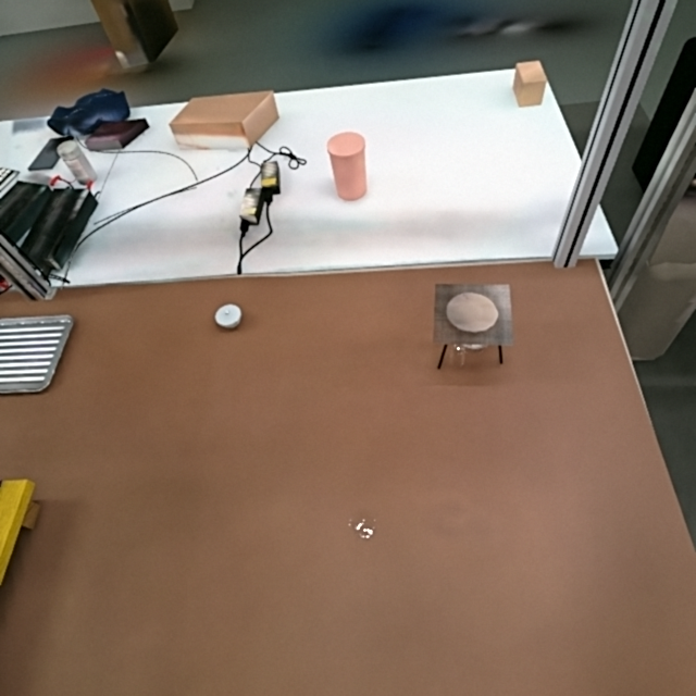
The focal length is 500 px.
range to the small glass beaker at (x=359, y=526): 77.8 centimeters
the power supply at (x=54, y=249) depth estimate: 116.4 centimeters
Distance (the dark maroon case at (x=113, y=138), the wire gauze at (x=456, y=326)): 116.3 centimeters
